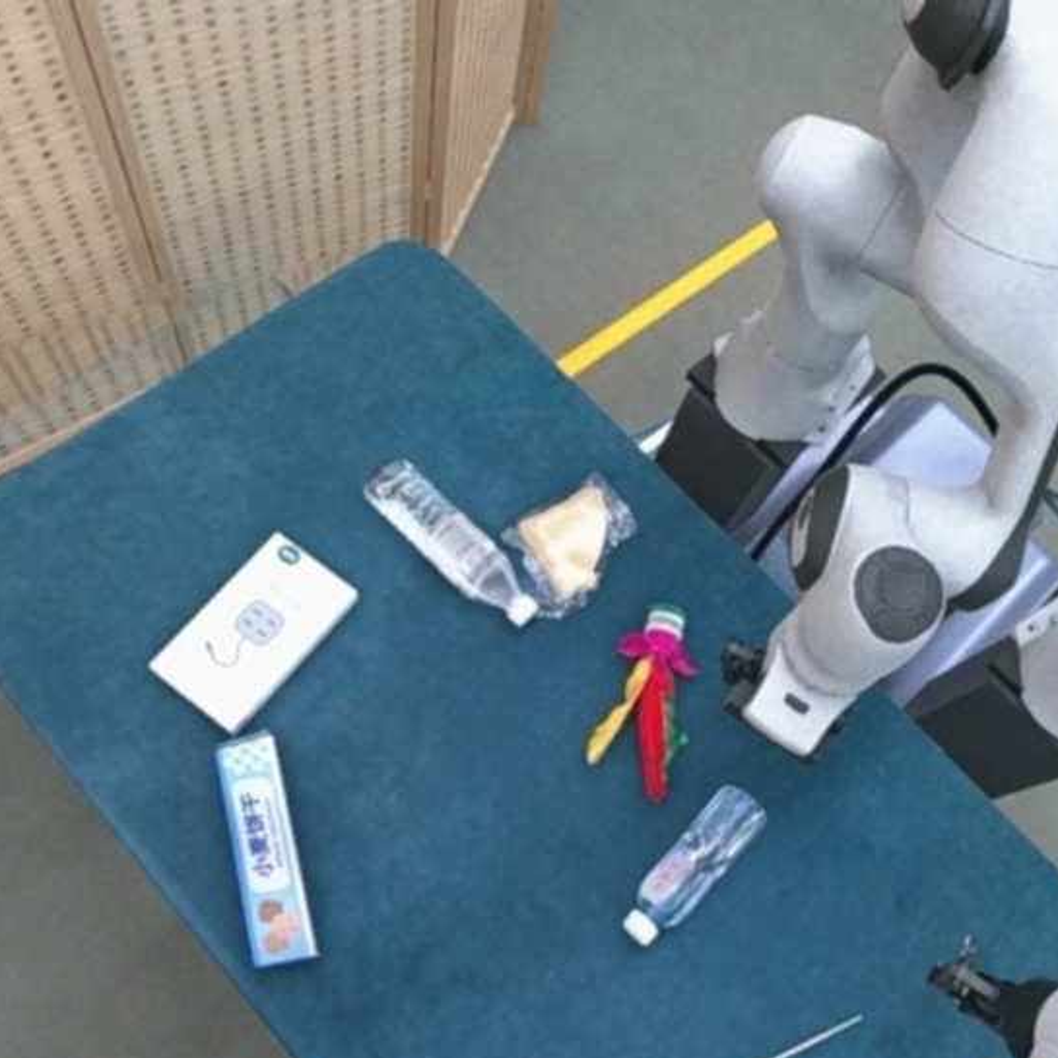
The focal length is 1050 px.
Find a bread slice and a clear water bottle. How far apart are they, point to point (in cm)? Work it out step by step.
Bread slice: at (583, 515), depth ≈ 120.9 cm
Clear water bottle: at (461, 542), depth ≈ 112.9 cm
Difference in the image plane ≈ 13.8 cm
Depth difference = 120.9 - 112.9 = 8.0 cm
Straight-line distance = √(difference in the image plane² + depth difference²) = √(13.8² + 8.0²) = 16.0 cm
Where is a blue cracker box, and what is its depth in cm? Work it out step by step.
Position in the image: (290, 921)
Edges: (240, 737), (288, 962)
Span in pixels = √((288 - 240)² + (962 - 737)²) = 230 px
True span ≈ 21.5 cm
Depth = focal length · true span / span in pixels = 1050 · 21.5 / 230 = 98.2 cm
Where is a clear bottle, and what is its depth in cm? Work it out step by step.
Position in the image: (730, 816)
Edges: (647, 918), (753, 796)
Span in pixels = √((753 - 647)² + (918 - 796)²) = 162 px
True span ≈ 16.2 cm
Depth = focal length · true span / span in pixels = 1050 · 16.2 / 162 = 105.0 cm
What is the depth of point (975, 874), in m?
1.136
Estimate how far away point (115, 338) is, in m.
1.784
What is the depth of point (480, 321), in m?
1.313
